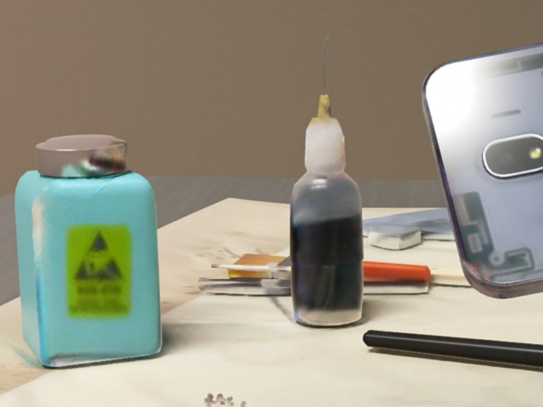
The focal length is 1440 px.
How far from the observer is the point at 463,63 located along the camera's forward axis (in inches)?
17.12

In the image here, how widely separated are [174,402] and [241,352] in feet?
0.253

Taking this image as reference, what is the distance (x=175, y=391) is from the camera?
599mm

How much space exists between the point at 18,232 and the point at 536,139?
0.311m

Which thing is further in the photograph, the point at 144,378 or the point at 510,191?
the point at 144,378

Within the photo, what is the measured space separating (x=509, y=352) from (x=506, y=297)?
21.7 centimetres

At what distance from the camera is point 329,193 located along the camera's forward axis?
682mm

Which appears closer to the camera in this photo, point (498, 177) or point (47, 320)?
point (498, 177)

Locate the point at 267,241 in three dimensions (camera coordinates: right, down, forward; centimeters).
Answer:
(-0.2, 2.4, 90.9)

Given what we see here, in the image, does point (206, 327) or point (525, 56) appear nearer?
point (525, 56)

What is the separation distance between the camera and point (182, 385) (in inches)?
23.89

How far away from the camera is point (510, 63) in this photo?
0.433 metres

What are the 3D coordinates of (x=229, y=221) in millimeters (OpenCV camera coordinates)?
(-28, 12, 957)

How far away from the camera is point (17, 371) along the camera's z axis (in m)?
0.631

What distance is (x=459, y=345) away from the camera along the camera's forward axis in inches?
24.62

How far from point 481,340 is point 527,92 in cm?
21.7

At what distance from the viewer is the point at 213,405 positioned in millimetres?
573
